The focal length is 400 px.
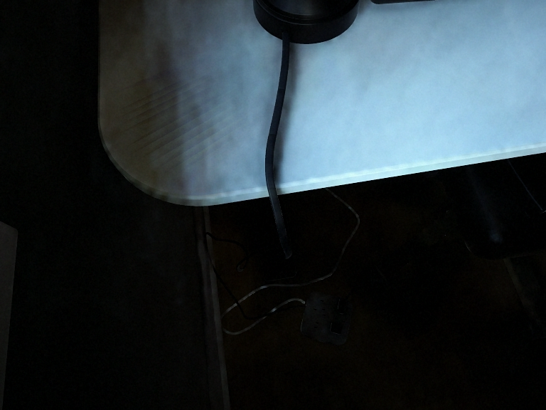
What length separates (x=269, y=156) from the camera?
0.264 metres

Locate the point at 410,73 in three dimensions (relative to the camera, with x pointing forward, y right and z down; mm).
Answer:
(301, 105, -100)

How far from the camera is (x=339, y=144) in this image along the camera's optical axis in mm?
280

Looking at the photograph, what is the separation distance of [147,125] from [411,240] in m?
0.761

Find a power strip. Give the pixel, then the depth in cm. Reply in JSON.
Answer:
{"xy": [323, 319], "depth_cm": 90.8}

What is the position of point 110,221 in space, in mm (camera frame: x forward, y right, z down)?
(417, -171, 17)

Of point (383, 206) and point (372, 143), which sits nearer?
point (372, 143)

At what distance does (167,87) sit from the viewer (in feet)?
0.995

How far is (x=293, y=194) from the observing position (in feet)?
3.496

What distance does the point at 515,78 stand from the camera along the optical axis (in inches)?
11.68

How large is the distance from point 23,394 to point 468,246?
0.539m

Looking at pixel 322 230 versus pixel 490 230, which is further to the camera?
pixel 322 230

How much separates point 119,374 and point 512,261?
0.849 m

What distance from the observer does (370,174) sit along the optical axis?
27.3 centimetres

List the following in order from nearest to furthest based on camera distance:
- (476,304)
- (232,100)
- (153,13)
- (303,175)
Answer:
(303,175) < (232,100) < (153,13) < (476,304)

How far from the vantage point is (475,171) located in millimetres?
544

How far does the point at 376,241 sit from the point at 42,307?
85.3cm

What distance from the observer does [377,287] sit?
3.175 feet
